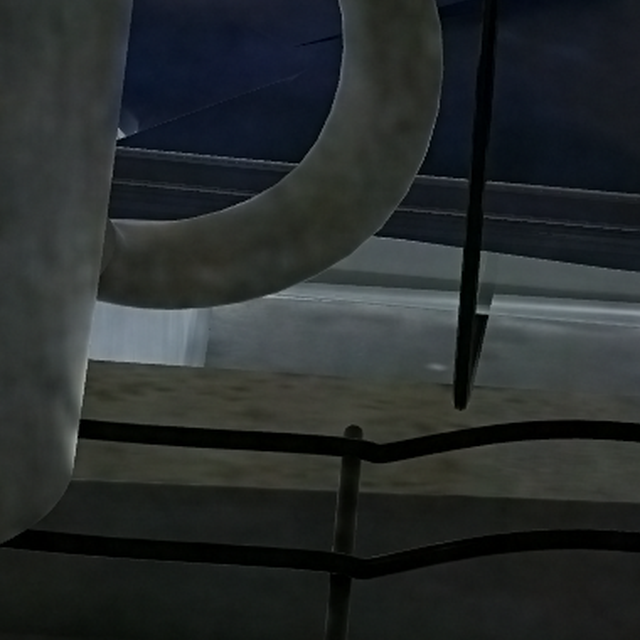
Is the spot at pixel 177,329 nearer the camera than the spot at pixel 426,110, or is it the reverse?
spot at pixel 426,110
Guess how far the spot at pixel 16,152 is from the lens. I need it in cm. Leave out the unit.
41.8
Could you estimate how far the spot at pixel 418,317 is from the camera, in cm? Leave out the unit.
122.7
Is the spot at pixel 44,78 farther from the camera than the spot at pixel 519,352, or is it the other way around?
spot at pixel 519,352
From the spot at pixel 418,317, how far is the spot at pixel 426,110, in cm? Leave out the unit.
74.7
